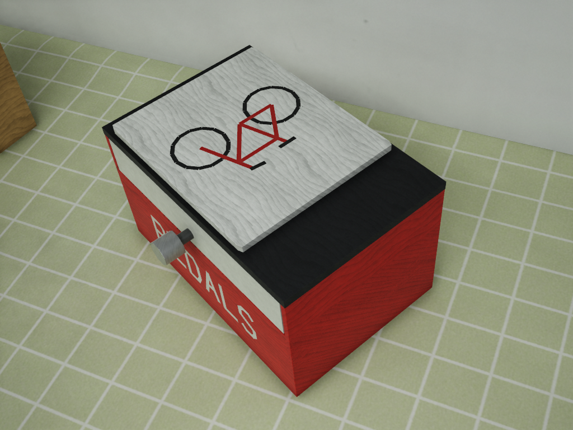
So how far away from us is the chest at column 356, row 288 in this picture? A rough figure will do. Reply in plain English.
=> Approximately 22 inches.
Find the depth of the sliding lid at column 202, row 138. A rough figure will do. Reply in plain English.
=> Somewhere near 23 inches.
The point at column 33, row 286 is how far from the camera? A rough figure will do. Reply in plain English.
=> Its depth is about 27 inches.
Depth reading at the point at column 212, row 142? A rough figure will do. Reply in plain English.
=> That's 23 inches.
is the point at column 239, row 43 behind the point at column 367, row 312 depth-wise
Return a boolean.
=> true
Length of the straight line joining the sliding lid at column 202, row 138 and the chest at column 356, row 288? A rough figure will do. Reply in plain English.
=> Around 7 inches, point to point.
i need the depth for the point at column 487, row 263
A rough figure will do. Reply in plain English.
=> Its depth is about 26 inches.
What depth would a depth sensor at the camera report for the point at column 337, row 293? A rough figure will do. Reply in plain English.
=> It's roughly 21 inches from the lens.
